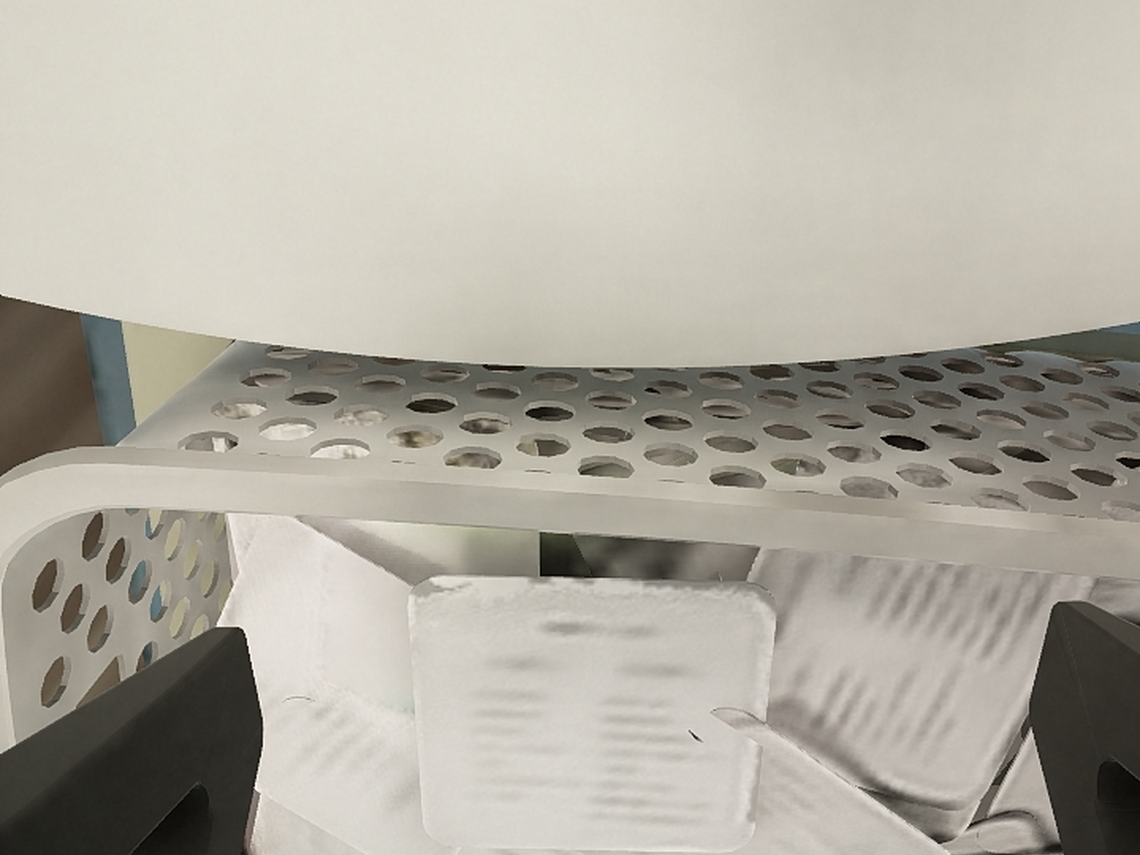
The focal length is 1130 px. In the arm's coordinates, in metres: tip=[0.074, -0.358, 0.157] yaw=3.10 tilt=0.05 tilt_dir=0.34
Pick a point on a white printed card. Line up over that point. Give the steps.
White printed card: pixel (634, 667)
Going straight down, the gripper lands at: (654, 314)
Offset right in the picture ≈ -0.002 m
Offset up in the picture ≈ -0.065 m
Picture right, in the arm's axes = (cos(yaw), sin(yaw)) = (cos(3.10), sin(3.10)) = (-0.999, 0.042)
Picture up, in the arm's axes = (-sin(yaw), cos(yaw)) = (-0.042, -0.999)
Move = offset right · picture right + offset up · picture up = -0.002 · (-0.999, 0.042) + (-0.065) · (-0.042, -0.999) = (0.005, 0.065) m
New position = tip + move = (0.074, -0.358) + (0.005, 0.065) = (0.079, -0.293) m
Length of the move = √(0.005² + 0.065²) = 0.065 m
Lined up before the move (within 0.02 m)? 0.065 ≥ 0.02, so no
